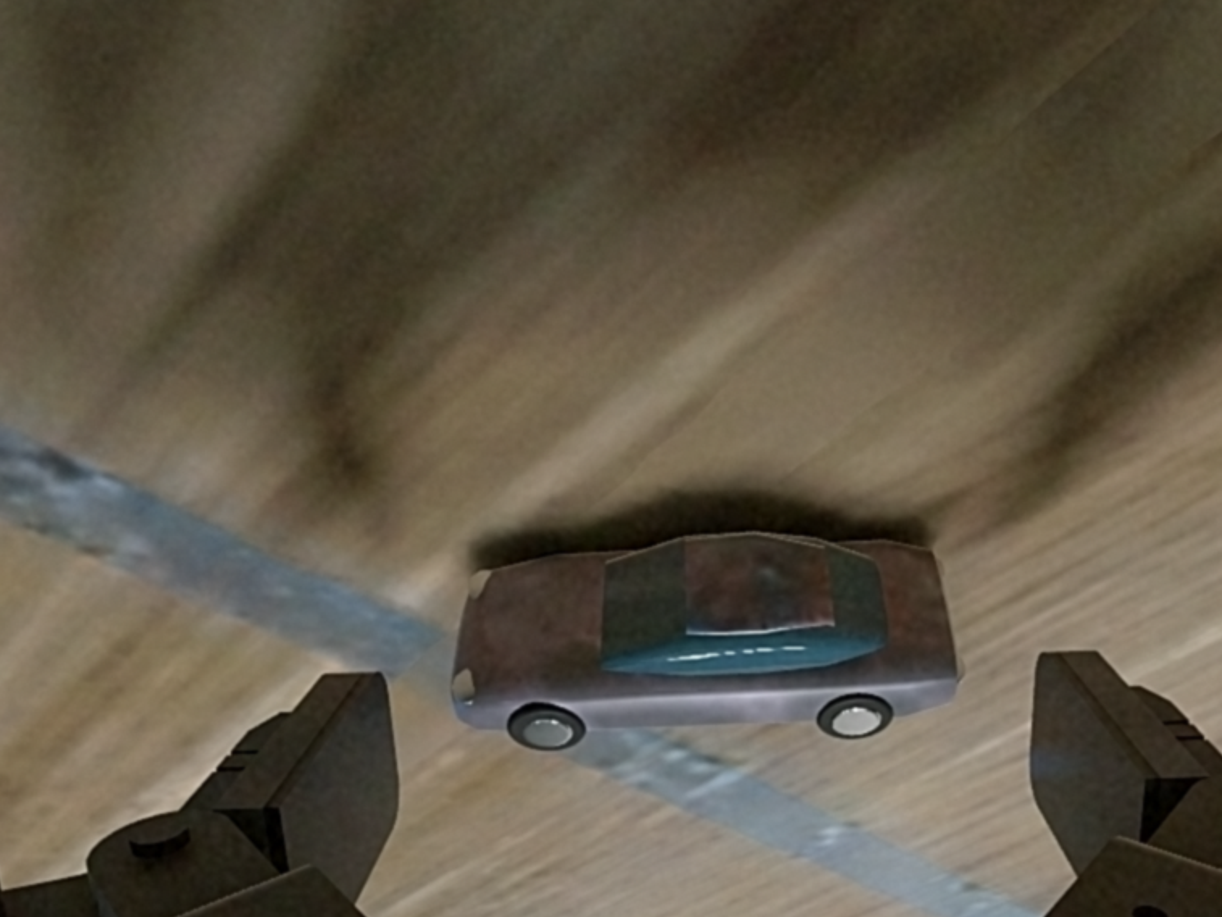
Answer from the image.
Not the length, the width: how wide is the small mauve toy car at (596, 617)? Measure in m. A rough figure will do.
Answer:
About 0.03 m
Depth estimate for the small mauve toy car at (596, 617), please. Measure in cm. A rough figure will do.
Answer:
About 16 cm
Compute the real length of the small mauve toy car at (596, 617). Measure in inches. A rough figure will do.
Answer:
About 3 in
